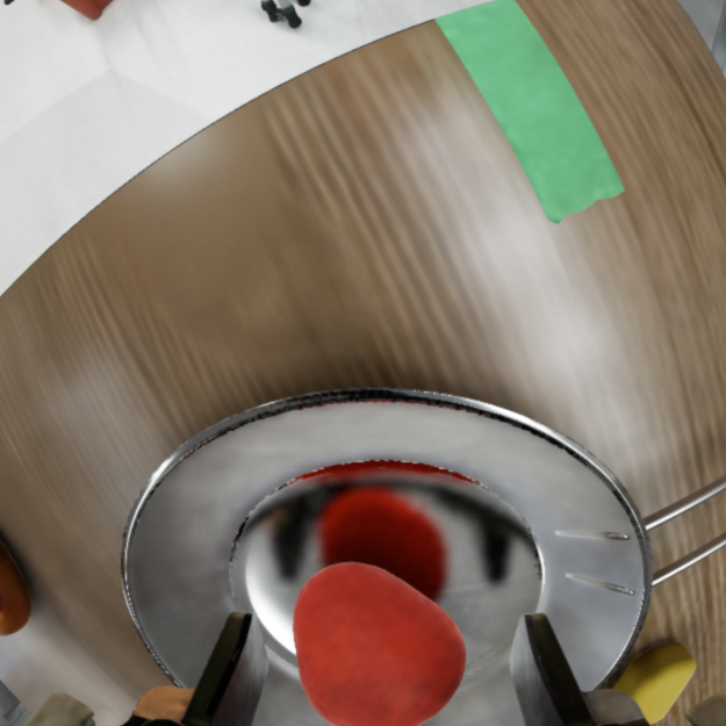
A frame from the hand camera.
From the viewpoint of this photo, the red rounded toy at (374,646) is 7.5 centimeters away.
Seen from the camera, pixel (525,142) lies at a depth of 8.7 centimeters.
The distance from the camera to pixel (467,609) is 11.0 centimeters.
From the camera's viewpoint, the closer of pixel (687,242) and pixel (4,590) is pixel (687,242).
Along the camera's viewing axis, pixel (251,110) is 9.0 centimeters out.
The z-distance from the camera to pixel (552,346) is 9.6 centimeters.
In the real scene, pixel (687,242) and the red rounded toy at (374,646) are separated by 12.2 centimeters, point to point.
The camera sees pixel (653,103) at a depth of 8.1 centimeters.
